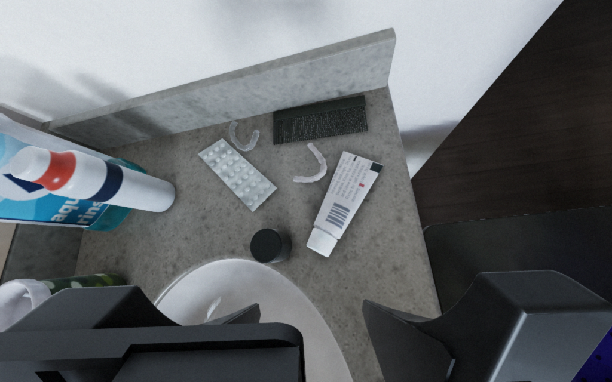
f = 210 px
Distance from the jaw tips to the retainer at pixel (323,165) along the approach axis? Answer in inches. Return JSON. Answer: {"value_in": 7.2}
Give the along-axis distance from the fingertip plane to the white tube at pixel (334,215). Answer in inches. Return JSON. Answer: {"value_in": 4.6}
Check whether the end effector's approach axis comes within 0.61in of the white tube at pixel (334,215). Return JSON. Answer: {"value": false}
